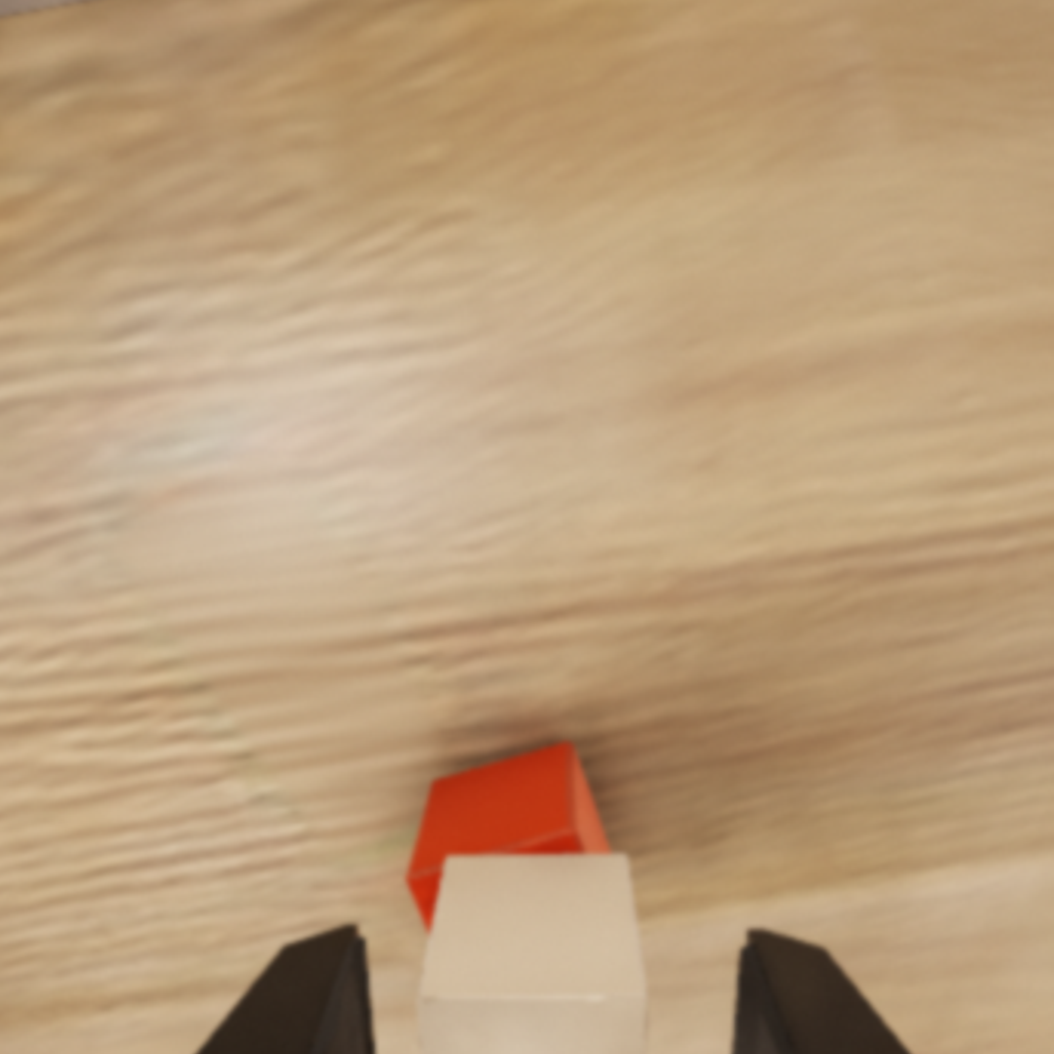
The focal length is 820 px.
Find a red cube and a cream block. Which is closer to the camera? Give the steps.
Red cube: at (490, 803), depth ≈ 14.5 cm
Cream block: at (545, 926), depth ≈ 11.4 cm
Depths: 11.4 < 14.5
Closer: cream block
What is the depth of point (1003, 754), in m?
0.161
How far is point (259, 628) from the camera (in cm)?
15.2
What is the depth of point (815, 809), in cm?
16.4
